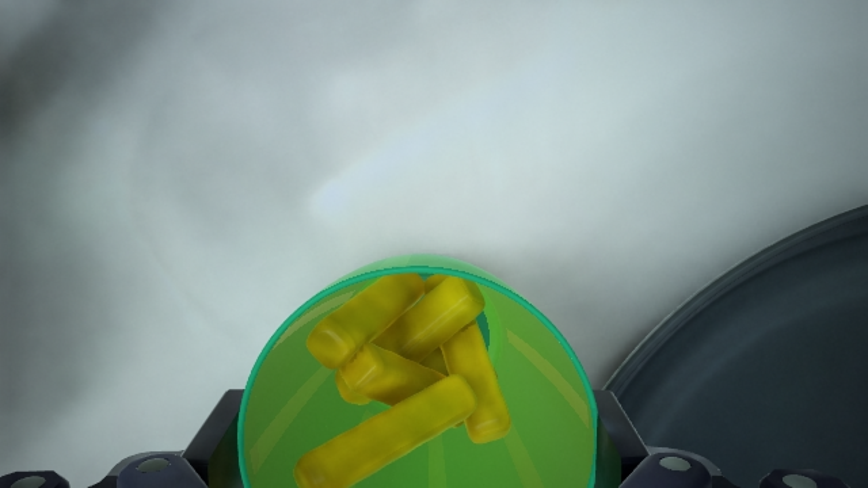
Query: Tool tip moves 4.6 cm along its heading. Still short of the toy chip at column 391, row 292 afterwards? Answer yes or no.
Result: no
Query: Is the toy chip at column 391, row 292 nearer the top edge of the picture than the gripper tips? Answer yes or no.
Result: yes
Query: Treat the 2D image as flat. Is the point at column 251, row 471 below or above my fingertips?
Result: below
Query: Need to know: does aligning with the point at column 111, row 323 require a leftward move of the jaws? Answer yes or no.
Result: yes
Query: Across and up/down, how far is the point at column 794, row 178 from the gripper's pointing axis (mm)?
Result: right by 113 mm, up by 53 mm
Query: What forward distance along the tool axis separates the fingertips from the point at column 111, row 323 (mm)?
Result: 54 mm
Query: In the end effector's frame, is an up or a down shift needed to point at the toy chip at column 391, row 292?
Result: up
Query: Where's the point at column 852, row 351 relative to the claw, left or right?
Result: right
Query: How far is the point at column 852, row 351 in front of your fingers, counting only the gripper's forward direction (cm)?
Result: 4.8 cm
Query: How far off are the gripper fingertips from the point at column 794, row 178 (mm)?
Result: 136 mm
